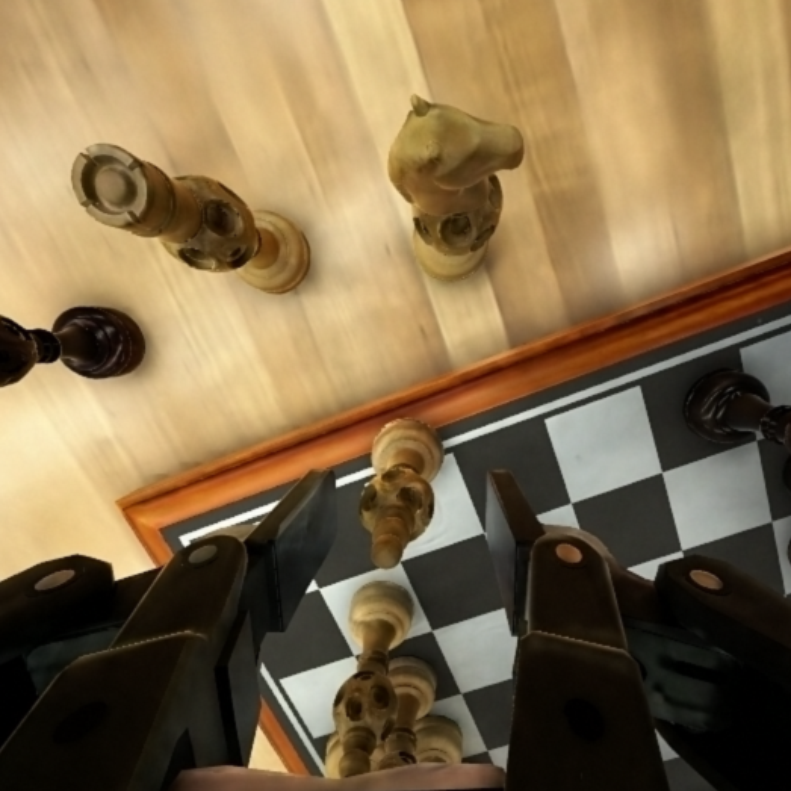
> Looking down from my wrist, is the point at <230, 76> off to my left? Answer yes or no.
Yes
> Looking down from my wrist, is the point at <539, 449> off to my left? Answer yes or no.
No
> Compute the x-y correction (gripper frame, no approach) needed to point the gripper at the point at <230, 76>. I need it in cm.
The gripper should go 7.1 centimetres to the left and 14.3 centimetres up.
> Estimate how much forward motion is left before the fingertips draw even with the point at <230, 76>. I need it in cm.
About 5.5 centimetres.
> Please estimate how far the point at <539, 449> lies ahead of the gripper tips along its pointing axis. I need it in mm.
Around 38 millimetres to go.
